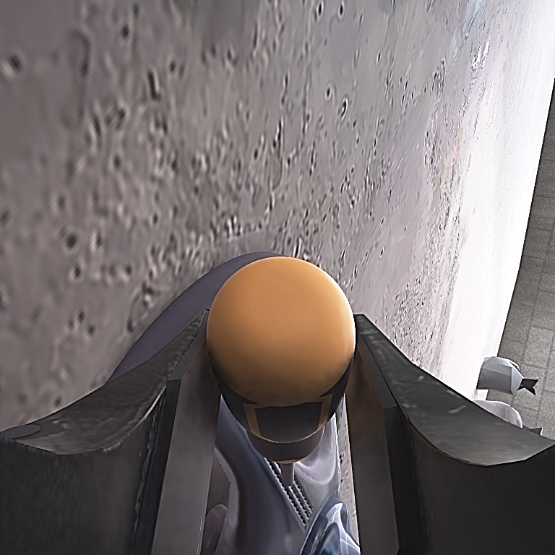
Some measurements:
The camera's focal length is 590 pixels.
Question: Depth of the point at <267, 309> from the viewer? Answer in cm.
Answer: 10.6

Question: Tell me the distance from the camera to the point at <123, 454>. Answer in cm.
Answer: 7.3

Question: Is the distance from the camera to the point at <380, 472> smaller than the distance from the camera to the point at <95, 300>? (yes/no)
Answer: Yes

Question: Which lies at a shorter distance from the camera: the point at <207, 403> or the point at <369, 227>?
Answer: point at <207, 403>

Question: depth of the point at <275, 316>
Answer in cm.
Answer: 10.5

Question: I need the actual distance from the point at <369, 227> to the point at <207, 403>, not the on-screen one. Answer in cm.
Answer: 55.4

